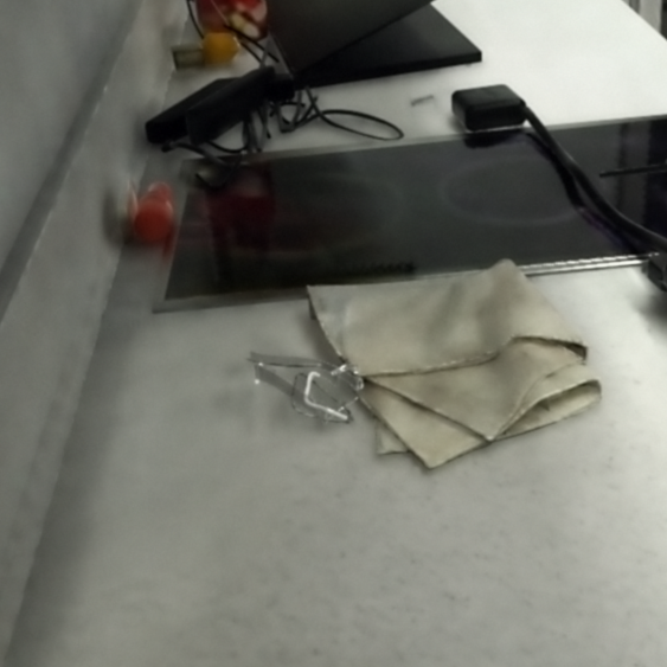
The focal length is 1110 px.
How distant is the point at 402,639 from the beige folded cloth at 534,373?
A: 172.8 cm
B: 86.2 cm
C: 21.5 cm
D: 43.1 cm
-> C
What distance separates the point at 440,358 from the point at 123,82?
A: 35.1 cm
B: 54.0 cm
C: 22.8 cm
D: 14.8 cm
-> B
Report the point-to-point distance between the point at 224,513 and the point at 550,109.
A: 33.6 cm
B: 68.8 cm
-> B
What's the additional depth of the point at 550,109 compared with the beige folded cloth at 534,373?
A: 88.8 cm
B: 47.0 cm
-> B
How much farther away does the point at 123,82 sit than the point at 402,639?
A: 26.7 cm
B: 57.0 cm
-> B
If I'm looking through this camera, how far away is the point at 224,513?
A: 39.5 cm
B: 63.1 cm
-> B
